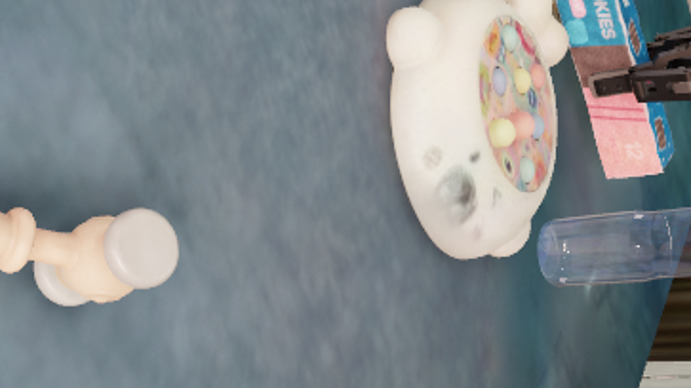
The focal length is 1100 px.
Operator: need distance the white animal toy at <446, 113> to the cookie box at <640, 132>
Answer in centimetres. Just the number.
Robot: 27.3
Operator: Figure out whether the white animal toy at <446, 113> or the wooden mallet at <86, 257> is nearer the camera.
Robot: wooden mallet
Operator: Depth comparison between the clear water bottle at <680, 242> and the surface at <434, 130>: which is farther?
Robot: clear water bottle at <680, 242>
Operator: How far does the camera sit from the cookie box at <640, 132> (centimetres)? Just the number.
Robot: 98.3
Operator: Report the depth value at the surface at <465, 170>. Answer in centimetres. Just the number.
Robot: 79.8
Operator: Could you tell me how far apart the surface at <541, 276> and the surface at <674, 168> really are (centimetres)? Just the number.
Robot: 47.3
